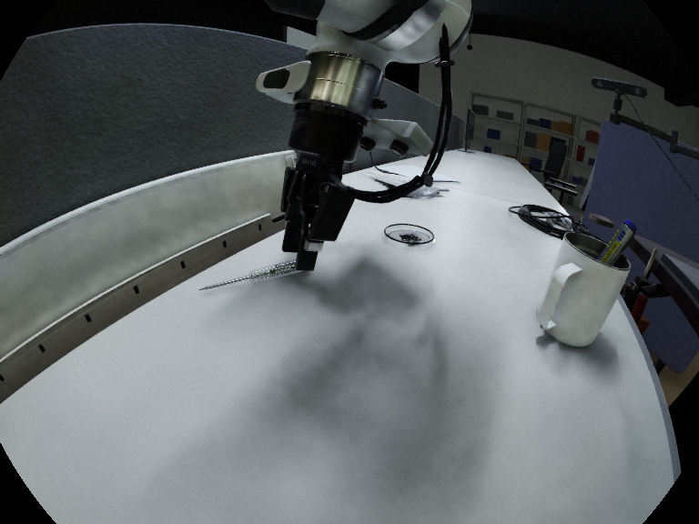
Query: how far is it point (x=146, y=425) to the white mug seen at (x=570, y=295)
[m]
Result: approx 0.372m
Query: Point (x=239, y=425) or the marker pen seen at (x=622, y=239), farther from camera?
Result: The marker pen seen at (x=622, y=239) is further.
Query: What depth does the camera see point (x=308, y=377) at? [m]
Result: Roughly 0.191m from the viewpoint.
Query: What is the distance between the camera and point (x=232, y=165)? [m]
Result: It's roughly 0.493m from the lens.
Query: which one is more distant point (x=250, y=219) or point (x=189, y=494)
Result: Point (x=250, y=219) is further away.
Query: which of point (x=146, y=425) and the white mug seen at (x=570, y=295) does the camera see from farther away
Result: I'd go with the white mug seen at (x=570, y=295).
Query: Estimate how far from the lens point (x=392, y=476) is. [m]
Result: Estimated at 0.123m.
